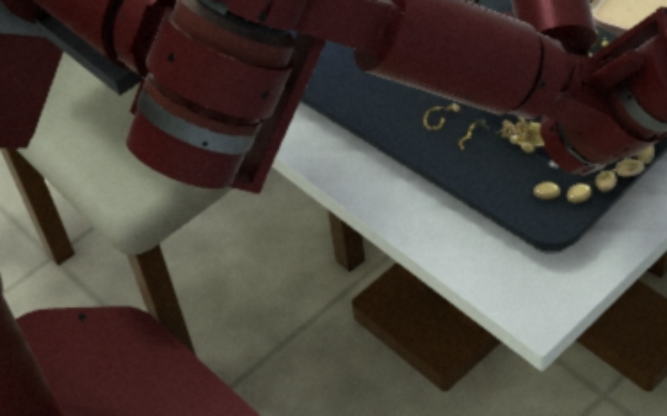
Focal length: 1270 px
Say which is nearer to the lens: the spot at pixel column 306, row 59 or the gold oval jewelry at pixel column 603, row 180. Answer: The spot at pixel column 306, row 59.
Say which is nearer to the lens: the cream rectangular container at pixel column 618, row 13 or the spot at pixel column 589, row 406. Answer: The cream rectangular container at pixel column 618, row 13.
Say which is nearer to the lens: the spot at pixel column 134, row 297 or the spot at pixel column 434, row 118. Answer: The spot at pixel column 434, row 118.
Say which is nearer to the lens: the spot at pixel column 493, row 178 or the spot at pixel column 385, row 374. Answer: The spot at pixel column 493, row 178.
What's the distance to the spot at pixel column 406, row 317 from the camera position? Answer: 6.9 ft.
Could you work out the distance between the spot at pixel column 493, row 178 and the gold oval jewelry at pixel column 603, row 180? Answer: 0.4 ft.
